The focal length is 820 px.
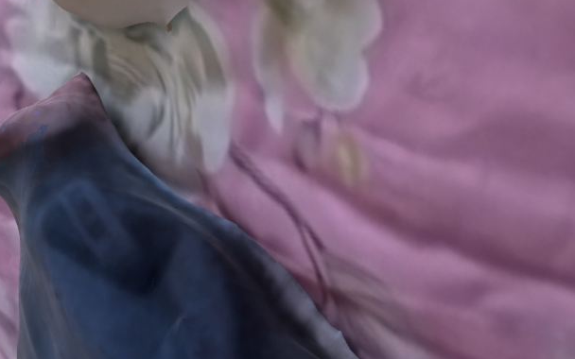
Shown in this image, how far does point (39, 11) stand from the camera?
36.6 cm

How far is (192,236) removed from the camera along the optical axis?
25.6cm

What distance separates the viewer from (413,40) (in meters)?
0.205

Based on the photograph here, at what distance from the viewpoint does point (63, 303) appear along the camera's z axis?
261 mm

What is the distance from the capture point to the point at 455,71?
7.74 inches

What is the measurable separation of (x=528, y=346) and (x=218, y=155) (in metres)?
0.120

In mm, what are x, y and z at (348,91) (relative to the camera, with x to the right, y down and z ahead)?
(17, -24, 225)

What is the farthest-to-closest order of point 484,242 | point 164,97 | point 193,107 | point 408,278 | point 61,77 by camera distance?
point 61,77 → point 164,97 → point 193,107 → point 408,278 → point 484,242

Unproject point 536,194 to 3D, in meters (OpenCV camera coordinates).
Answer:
(0.057, 0.003, 0.188)

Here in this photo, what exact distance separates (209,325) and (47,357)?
0.395 feet

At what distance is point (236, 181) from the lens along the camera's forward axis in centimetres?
26.9

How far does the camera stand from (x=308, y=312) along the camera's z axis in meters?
0.252

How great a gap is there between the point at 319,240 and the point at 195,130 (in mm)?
69

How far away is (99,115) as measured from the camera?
1.052 feet

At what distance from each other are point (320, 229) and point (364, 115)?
1.64 inches

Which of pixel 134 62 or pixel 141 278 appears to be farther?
pixel 134 62

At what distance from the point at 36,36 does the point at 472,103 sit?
9.51 inches

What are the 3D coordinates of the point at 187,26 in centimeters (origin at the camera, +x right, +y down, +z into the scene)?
(-3.4, -5.2, 27.6)

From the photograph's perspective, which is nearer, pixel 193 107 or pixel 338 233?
pixel 338 233

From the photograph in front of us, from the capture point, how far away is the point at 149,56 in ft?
1.026

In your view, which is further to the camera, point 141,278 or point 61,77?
point 61,77

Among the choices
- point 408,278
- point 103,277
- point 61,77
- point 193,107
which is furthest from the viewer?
point 61,77

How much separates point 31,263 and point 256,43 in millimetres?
130
